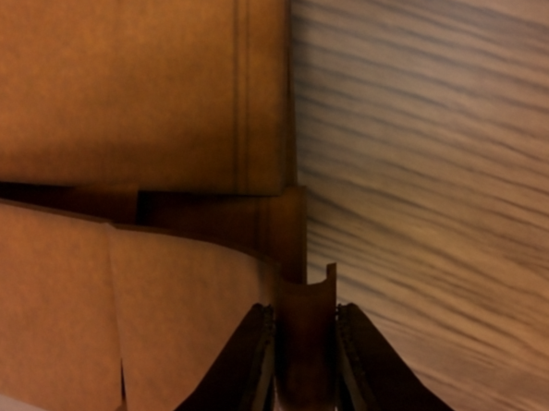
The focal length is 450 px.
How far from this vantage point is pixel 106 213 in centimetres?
18.1

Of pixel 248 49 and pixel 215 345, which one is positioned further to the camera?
pixel 248 49

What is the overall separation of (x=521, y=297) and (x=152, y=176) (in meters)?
0.180

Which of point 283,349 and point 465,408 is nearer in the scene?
point 283,349

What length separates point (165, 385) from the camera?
150 millimetres

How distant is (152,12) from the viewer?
16.9 cm

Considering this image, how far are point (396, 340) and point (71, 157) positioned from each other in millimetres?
171

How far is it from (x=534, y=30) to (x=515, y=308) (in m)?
0.127

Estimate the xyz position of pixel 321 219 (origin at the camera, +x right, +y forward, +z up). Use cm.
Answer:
(2.1, 20.3, -0.6)

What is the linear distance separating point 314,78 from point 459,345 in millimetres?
149

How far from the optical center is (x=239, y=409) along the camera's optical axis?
0.058 m

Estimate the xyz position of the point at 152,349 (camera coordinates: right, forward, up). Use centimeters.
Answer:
(-4.0, 14.9, -4.7)

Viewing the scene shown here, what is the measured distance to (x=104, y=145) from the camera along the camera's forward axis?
181 mm

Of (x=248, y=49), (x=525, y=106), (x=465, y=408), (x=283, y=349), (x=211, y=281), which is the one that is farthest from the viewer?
(x=465, y=408)

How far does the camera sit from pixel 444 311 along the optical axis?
21.5 cm

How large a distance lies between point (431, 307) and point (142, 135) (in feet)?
0.505

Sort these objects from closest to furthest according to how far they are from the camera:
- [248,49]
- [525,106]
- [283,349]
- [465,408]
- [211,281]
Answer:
[283,349], [211,281], [248,49], [525,106], [465,408]

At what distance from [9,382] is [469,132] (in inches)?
8.47

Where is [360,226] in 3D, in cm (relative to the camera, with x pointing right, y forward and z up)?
(4.0, 20.4, -1.0)

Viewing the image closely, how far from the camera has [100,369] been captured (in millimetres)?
163

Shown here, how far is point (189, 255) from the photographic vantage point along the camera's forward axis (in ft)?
0.435

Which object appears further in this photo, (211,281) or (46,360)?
(46,360)

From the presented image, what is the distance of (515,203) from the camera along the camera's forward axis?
19.9 centimetres
